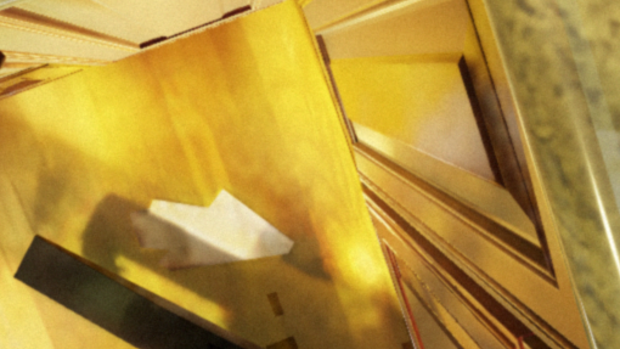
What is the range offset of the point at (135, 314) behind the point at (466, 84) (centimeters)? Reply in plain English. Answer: Roughly 63.6 cm.
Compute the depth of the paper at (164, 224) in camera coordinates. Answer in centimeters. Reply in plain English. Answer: Estimated at 117.3 cm.
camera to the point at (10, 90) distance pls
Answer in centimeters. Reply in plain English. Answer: Approximately 93.9 cm.
